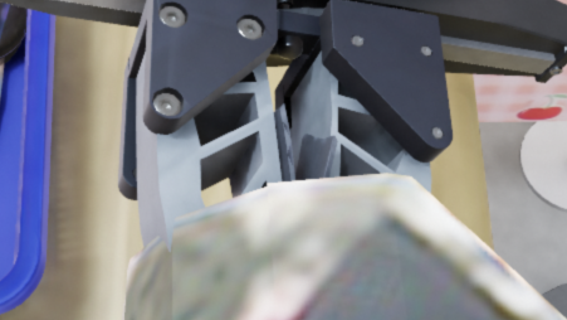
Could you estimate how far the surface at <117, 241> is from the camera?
61.3 centimeters

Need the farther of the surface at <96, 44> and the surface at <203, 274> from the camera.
the surface at <96, 44>

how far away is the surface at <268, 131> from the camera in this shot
17.2 centimeters

